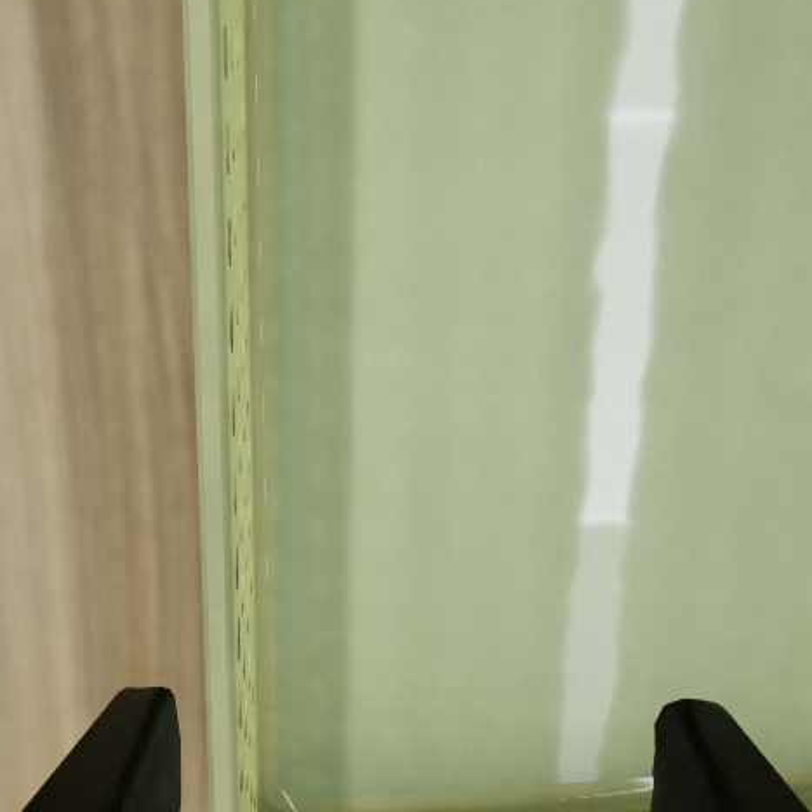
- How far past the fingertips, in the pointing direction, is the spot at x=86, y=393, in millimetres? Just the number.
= 133
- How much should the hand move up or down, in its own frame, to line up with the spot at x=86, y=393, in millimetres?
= down 56
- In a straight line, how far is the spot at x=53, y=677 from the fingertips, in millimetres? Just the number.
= 194
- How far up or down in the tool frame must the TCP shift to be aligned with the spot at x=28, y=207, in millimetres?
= down 13
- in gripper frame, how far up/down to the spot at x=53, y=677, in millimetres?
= down 131
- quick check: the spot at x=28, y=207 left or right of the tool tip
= left
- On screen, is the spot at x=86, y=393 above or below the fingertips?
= above
